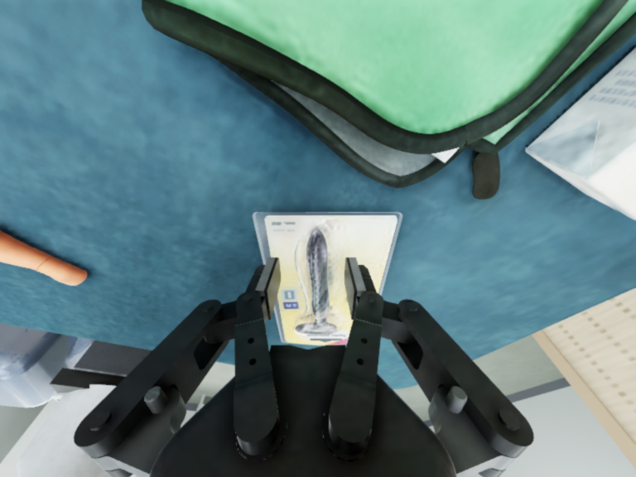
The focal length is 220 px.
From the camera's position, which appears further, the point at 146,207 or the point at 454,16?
the point at 146,207

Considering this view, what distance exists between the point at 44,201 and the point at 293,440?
21.1cm

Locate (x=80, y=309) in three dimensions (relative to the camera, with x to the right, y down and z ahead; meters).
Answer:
(-0.244, 0.073, 0.227)

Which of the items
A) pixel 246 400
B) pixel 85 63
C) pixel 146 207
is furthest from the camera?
pixel 146 207

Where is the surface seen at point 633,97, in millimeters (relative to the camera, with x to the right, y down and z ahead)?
(129, -58, 90)

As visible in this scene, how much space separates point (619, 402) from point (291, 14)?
830 millimetres

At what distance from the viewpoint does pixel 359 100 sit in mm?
88

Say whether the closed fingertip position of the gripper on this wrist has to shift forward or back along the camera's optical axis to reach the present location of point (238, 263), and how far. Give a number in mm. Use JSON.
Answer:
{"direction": "forward", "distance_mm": 30}

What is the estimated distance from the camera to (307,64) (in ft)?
0.256

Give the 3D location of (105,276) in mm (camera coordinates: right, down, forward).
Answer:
(-187, 33, 194)

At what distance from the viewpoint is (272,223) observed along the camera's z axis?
0.151m

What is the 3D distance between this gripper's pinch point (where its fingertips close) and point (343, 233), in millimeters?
35

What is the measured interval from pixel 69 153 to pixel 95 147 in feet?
0.056

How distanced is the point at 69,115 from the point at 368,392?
0.188 meters

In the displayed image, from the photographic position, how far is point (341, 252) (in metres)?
0.169

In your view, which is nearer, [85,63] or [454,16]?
[454,16]

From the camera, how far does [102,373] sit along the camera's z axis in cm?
34.1

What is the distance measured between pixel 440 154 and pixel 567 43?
0.050 meters

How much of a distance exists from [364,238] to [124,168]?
159 mm

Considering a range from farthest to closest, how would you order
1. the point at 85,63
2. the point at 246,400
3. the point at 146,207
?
the point at 146,207, the point at 85,63, the point at 246,400

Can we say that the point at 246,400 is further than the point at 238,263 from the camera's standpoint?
No

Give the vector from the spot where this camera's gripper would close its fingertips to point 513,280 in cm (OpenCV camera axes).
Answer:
(18.0, 1.4, 4.4)

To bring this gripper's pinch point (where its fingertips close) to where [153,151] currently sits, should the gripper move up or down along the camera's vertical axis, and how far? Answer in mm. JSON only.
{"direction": "up", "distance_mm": 73}

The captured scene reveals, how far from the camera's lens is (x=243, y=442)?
0.057 meters

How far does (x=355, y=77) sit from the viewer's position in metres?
0.082

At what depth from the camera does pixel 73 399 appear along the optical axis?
12.63 inches

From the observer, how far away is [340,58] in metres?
0.078
